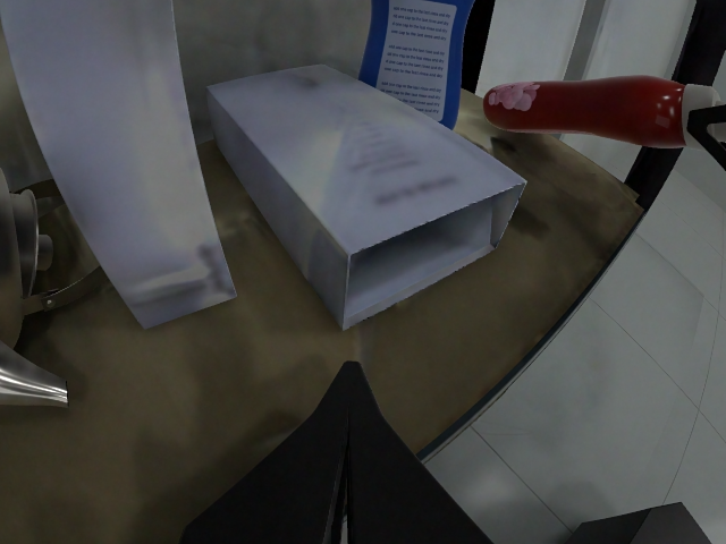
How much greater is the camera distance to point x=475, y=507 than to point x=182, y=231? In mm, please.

Approximately 429 mm.

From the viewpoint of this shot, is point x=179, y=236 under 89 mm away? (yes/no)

No.

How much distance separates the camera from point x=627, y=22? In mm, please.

Approximately 704 mm.

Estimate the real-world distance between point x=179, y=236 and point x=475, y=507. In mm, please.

Approximately 706 mm.

